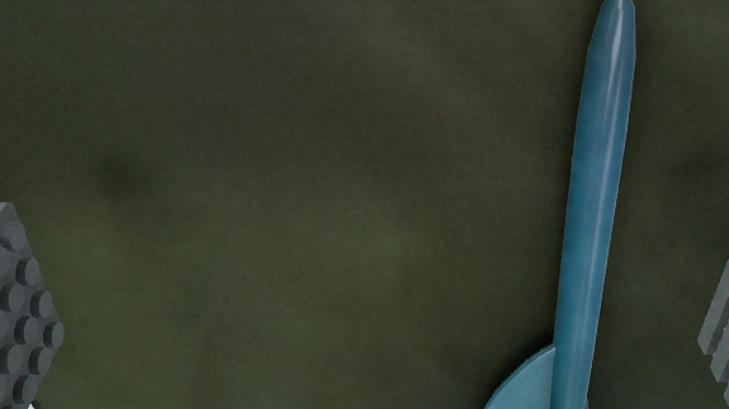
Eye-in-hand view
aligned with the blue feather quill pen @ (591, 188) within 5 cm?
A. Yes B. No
A
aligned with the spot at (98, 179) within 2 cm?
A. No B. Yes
A
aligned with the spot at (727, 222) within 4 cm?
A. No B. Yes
A
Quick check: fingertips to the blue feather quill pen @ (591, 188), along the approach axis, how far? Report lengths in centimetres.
1.1 cm.
